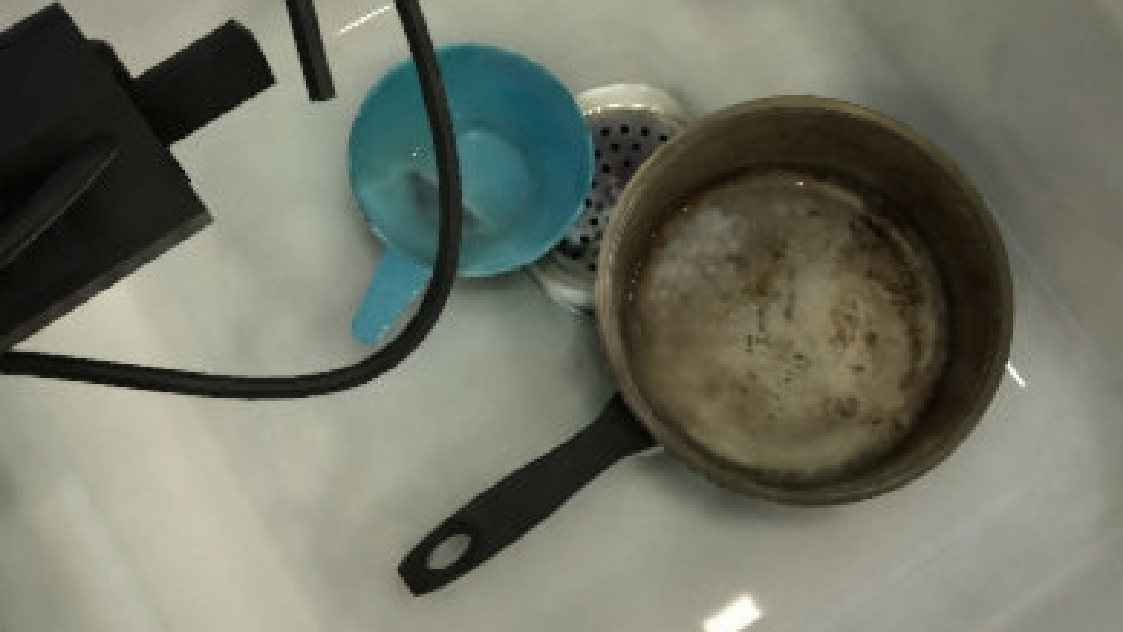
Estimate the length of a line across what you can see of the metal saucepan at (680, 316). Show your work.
True span ~ 13.0 cm
Edge pixels: (647, 159), (717, 484)
Span in the image = sqrt((717 - 647)**2 + (484 - 159)**2) = 332 px
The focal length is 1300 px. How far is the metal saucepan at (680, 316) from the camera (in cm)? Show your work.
Depth = focal length * true span / span in the image = 1300 * 13.0 / 332 = 50.9 cm
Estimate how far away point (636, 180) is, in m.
0.51
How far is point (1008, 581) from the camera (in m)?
0.52
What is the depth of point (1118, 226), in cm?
50.2
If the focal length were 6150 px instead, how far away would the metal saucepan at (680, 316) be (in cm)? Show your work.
Depth = focal length * true span / span in the image = 6150 * 13.0 / 332 = 240.8 cm
